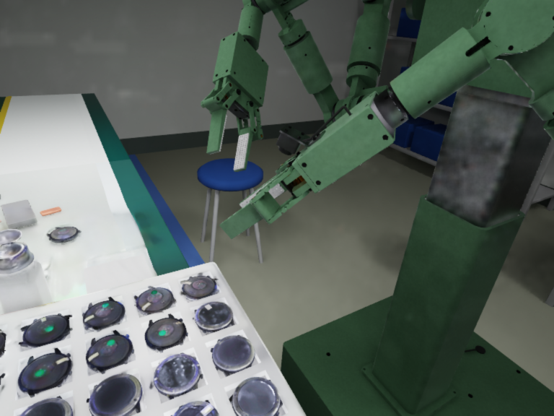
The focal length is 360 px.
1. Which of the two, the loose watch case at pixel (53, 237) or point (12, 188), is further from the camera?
point (12, 188)
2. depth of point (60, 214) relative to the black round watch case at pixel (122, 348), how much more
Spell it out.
three hundred sixty-two millimetres
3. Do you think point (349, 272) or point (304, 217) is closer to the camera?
point (349, 272)
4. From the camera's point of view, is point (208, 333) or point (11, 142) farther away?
point (11, 142)
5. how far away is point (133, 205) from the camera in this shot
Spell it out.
eight hundred thirty-nine millimetres
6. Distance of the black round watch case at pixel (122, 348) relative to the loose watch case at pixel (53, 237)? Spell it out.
three hundred eighty millimetres
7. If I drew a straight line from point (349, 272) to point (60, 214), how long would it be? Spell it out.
one thousand four hundred eighteen millimetres
